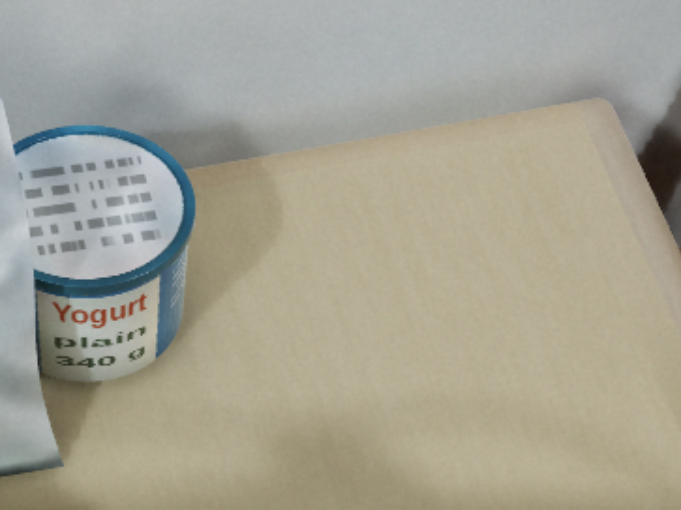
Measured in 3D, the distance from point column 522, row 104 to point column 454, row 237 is 11 cm.
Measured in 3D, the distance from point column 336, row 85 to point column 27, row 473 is 24 cm.
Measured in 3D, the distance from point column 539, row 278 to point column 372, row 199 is 9 cm.
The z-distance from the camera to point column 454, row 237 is 104 cm.
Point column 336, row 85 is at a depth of 107 cm.
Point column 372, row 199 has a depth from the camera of 105 cm.
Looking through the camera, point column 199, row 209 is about 104 cm away.
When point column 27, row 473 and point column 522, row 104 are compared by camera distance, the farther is point column 522, row 104.
